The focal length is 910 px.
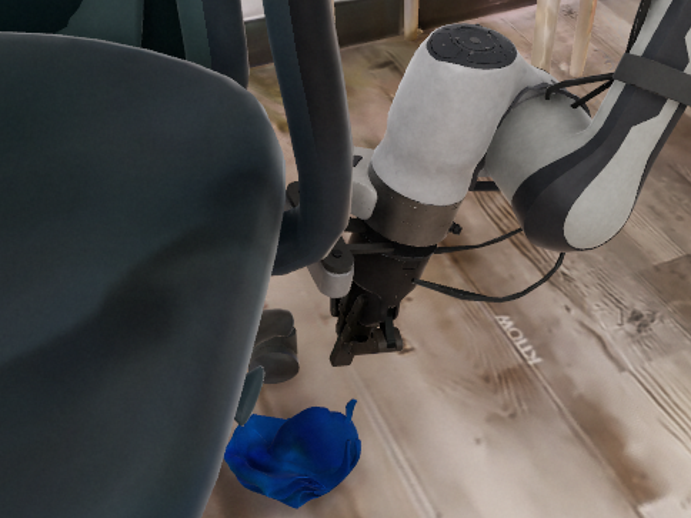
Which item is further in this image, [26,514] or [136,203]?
[136,203]

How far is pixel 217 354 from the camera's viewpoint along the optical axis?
0.48 metres

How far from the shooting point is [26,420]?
1.404 feet

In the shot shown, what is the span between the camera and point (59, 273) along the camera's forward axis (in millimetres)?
506

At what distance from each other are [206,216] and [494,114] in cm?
27.5

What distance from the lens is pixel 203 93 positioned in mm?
657

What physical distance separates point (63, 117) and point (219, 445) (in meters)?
0.28

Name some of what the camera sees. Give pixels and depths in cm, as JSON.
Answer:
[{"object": "blue cloth", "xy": [329, 445], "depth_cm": 92.3}]

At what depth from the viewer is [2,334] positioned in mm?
471

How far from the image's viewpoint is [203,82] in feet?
2.20

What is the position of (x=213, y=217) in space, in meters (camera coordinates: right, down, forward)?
(-0.079, -0.025, 0.547)

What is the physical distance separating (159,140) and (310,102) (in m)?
0.14

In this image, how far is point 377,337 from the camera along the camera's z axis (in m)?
0.83

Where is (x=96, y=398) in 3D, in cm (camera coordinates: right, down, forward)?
(-11.9, 6.7, 43.8)

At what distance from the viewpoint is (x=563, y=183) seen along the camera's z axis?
68.6 cm

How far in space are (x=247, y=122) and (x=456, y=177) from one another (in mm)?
197
